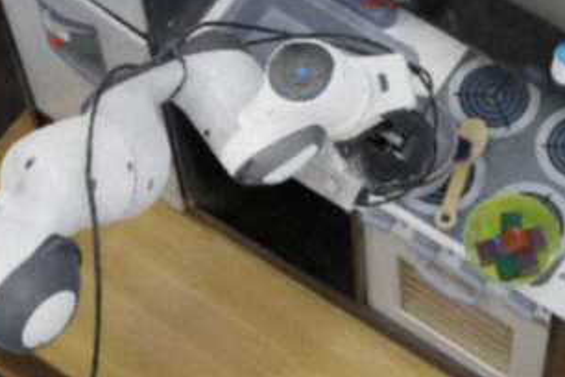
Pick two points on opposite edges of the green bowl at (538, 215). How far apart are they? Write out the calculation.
Actual size ≈ 11.5 cm
Opposite edges: (475, 267), (548, 209)
Size in the image = sqrt((548 - 475)^2 + (267 - 209)^2) = 93 px
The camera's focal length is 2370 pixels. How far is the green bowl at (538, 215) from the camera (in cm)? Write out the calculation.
Depth = focal length * actual size / size in the image = 2370 * 11.5 / 93 = 293.1 cm
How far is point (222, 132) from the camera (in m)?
2.549
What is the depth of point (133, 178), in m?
2.343
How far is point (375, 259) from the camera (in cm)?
319.7
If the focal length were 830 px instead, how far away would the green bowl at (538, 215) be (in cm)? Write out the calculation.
Depth = focal length * actual size / size in the image = 830 * 11.5 / 93 = 102.6 cm
